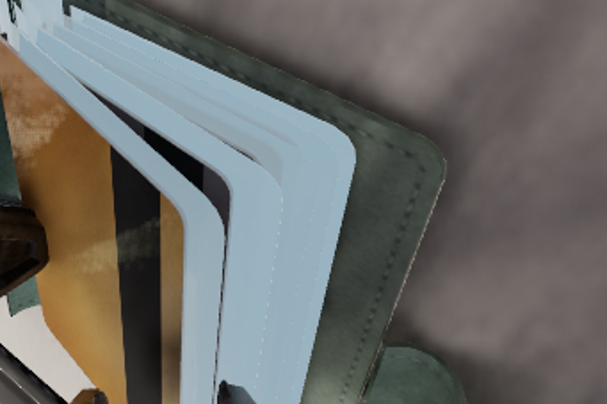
Point (303, 104): left or right of the hand? -> right
Gripper aimed at the gold card seen at (136, 241), within 0.6 inches? -> no
Fingertips to point (79, 130), what's the distance, in inches? Roughly is fine. -> 2
Going 1 inch along the direction the fingers point: short of point (303, 104) still? -> no
Determine whether point (356, 358) is within 0.65 inches of the end-effector fingertips. -> no
